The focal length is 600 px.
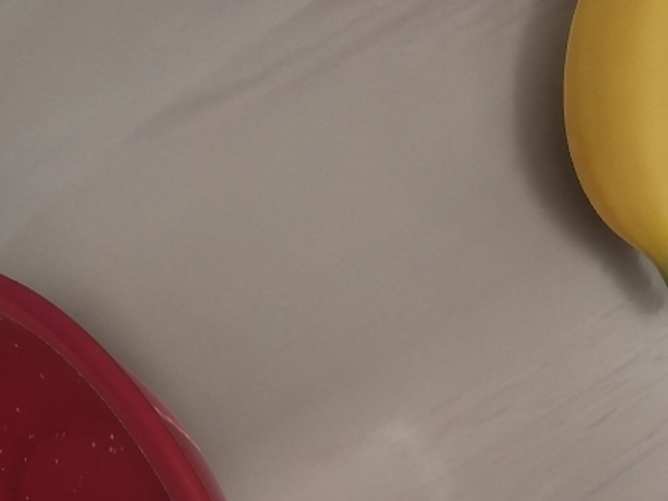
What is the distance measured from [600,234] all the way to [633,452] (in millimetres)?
68

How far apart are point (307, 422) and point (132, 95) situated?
0.423 feet

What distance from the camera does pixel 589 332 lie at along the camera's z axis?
0.167m

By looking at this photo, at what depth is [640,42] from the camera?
133 millimetres

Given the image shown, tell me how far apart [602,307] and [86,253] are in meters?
0.173

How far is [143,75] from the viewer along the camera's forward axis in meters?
0.201

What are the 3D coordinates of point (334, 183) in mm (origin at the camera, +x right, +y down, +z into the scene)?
(0, -21, 185)

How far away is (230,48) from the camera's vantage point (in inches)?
7.68

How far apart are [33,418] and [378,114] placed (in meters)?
0.147

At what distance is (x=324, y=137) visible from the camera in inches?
7.34

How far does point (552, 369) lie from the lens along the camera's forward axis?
168 millimetres

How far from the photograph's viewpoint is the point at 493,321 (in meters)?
0.173

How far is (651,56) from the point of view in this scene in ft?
0.435

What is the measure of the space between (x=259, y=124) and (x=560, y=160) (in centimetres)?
9.6

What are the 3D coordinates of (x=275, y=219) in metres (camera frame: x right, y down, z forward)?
(-0.019, -0.010, 0.187)

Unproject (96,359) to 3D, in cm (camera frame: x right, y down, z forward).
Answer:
(-4.3, 1.9, 10.0)

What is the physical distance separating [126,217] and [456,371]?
0.121 metres

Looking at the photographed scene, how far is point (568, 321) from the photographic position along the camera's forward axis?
0.553 ft
